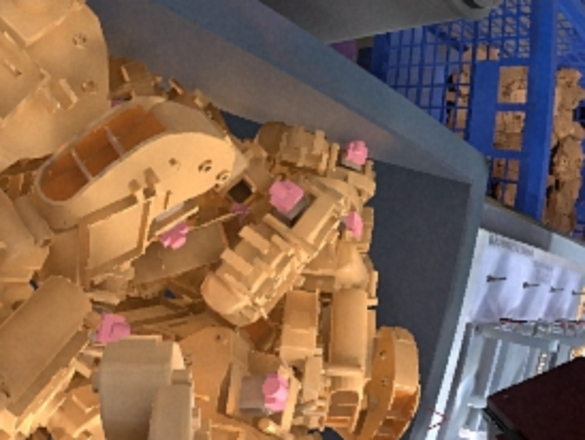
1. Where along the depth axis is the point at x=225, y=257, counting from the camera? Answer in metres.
Approximately 0.23 metres
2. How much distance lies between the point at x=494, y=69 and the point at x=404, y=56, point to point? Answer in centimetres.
Approximately 36 centimetres
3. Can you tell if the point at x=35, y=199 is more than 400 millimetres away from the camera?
No
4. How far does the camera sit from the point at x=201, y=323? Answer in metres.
Approximately 0.28 metres
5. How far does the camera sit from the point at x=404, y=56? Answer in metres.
Approximately 1.46 metres
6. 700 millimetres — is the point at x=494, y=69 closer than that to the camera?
No
